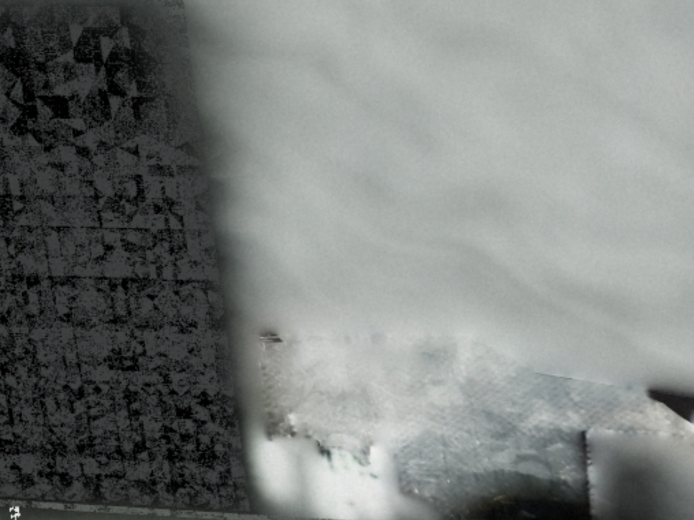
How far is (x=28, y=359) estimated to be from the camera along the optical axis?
435.3cm

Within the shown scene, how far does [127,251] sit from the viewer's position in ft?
13.791

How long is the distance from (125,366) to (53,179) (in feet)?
1.166

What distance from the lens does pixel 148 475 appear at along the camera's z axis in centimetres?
439.2

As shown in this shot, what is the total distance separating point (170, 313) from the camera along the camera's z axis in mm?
4234

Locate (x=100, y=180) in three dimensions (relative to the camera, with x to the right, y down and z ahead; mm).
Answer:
(-406, -130, 4158)

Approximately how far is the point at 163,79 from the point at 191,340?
47.1 cm

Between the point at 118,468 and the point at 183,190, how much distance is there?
22.44 inches

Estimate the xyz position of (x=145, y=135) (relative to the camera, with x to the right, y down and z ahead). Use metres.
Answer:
(-0.327, -0.202, 4.098)

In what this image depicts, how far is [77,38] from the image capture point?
405.4 centimetres

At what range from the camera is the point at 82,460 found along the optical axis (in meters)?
4.415

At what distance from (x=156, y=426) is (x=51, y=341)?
0.760ft

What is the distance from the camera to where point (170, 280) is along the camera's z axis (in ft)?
13.798

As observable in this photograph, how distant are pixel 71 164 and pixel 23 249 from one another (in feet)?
0.632

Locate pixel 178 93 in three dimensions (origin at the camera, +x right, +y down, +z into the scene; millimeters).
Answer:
(-270, -267, 4048)

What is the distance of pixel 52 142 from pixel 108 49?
8.04 inches

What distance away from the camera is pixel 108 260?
13.847ft

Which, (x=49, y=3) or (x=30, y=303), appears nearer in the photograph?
(x=49, y=3)

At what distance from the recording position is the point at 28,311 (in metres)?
4.310
